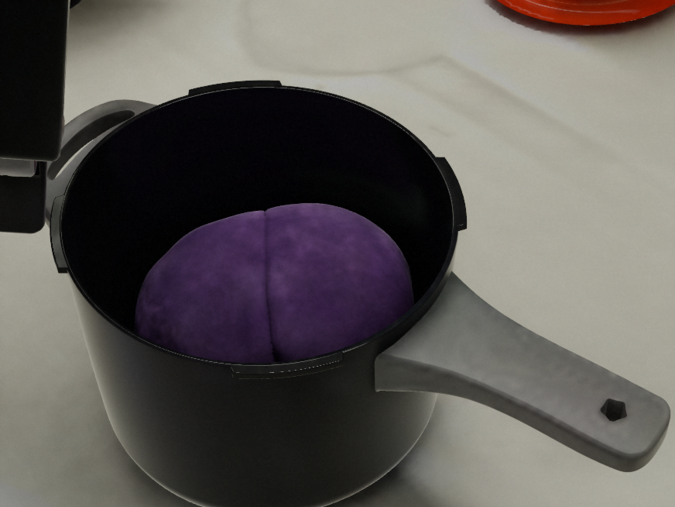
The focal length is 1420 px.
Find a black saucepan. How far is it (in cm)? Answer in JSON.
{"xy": [471, 353], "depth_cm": 38.1}
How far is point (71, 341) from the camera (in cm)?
48.7
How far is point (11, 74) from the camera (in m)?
0.277
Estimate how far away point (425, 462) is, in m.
0.447
